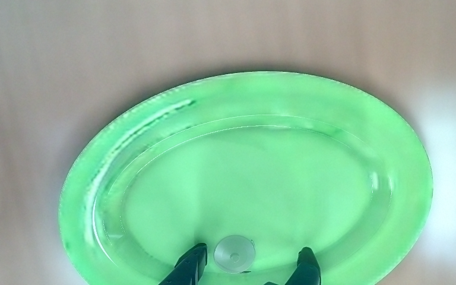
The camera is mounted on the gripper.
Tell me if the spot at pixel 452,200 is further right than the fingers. Yep.
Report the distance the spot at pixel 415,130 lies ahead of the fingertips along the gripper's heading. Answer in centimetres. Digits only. 1.3
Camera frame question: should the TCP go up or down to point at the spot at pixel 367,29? up
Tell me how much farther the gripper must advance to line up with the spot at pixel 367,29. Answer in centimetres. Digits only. 1.1
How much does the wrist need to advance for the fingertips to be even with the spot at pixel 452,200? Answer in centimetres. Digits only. 1.4
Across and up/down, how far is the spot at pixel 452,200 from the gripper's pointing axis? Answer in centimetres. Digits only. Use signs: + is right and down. (15.1, -2.7)
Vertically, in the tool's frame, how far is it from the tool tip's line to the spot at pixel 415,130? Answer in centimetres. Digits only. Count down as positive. -7.6
